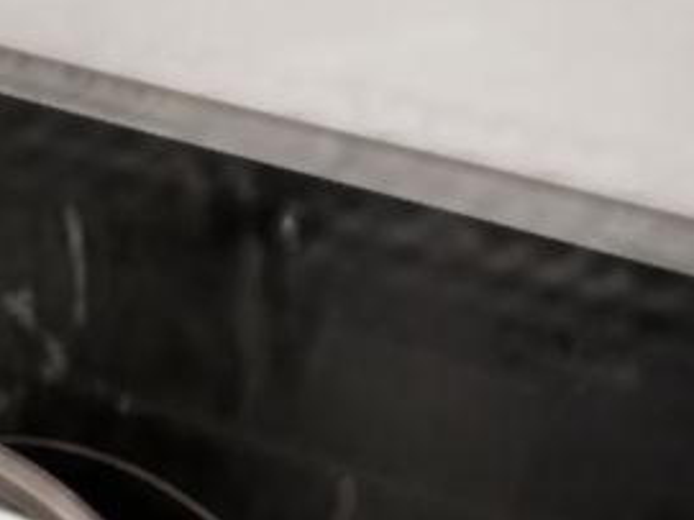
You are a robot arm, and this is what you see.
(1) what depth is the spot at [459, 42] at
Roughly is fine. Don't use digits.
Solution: nineteen centimetres
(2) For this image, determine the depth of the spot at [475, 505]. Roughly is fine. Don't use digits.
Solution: seventeen centimetres
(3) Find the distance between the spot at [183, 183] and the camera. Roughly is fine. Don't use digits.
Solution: eighteen centimetres
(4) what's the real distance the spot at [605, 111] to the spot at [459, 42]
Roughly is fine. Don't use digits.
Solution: two centimetres
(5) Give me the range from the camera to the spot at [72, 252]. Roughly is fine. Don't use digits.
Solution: eighteen centimetres
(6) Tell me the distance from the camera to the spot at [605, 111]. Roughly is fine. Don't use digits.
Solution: eighteen centimetres
